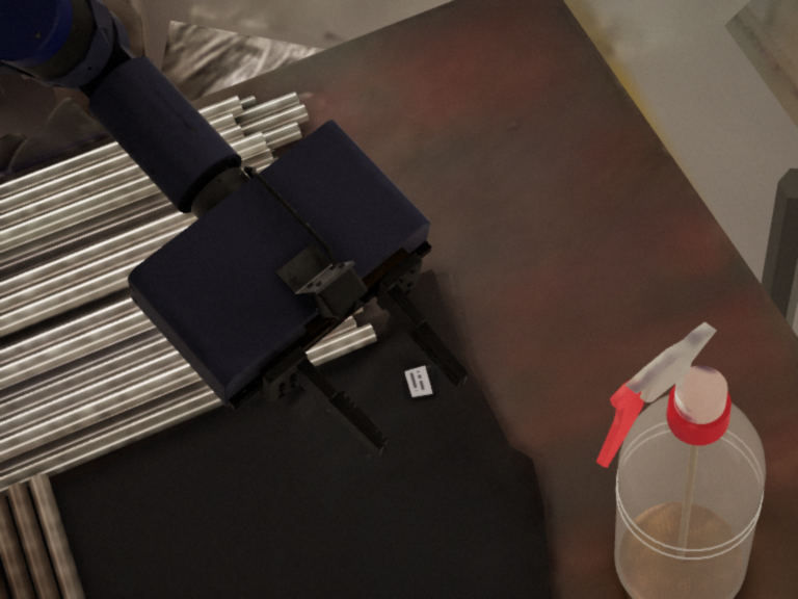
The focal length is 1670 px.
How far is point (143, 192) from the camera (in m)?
1.275
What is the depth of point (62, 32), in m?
0.893
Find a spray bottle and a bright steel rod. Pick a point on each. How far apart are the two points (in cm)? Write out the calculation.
Spray bottle: pixel (700, 548), depth ≈ 98.2 cm
Bright steel rod: pixel (90, 344), depth ≈ 120.2 cm
Offset in the image plane ≈ 41.5 cm
Depth offset = 120.2 − 98.2 = 22.0 cm
Distance = √(offset in the image plane² + depth offset²) = √(41.5² + 22.0²) = 47.0 cm
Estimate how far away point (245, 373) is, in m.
0.898
